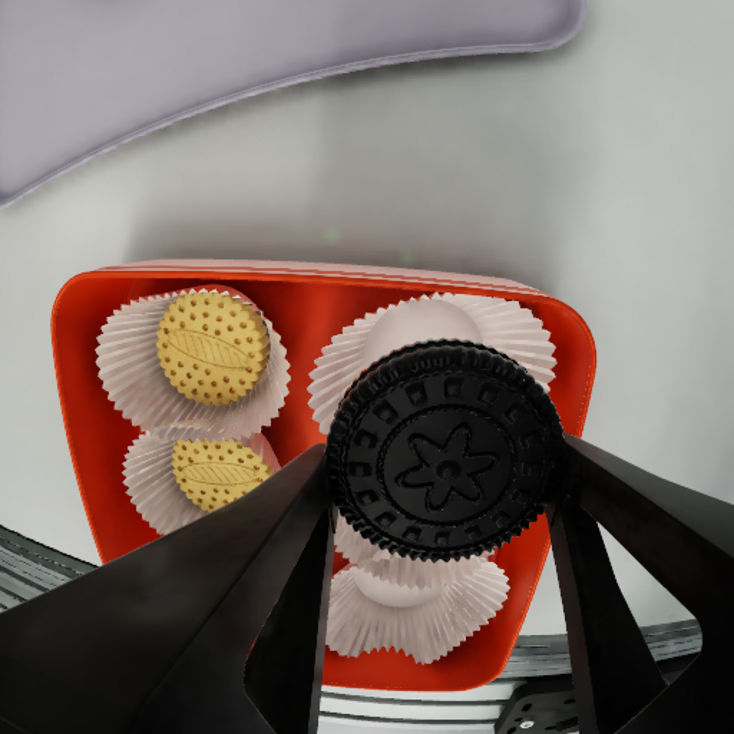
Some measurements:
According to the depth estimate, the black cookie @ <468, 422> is 80 millimeters from the camera.
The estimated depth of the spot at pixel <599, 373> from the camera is 177 millimeters.
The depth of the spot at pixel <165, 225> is 172 millimeters.
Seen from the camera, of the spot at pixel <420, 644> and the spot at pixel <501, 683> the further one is the spot at pixel <501, 683>.
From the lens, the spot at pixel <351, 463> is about 84 millimeters away.
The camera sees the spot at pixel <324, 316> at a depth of 177 millimeters.
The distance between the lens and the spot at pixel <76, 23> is 141 millimeters.
